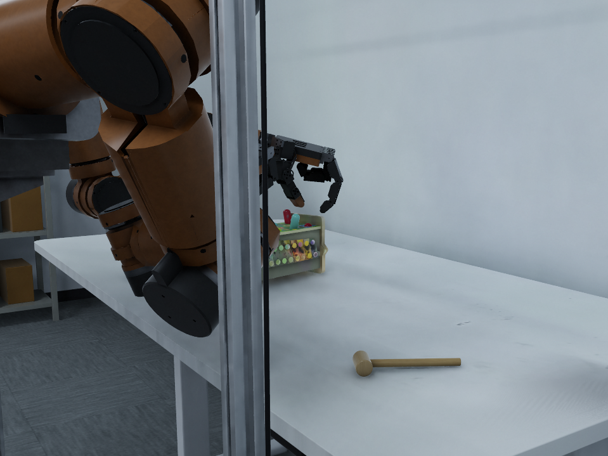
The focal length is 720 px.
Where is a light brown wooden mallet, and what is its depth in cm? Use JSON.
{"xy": [363, 359], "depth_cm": 101.4}
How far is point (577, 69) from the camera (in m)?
1.541
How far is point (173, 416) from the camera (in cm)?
285.1
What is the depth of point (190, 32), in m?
0.670
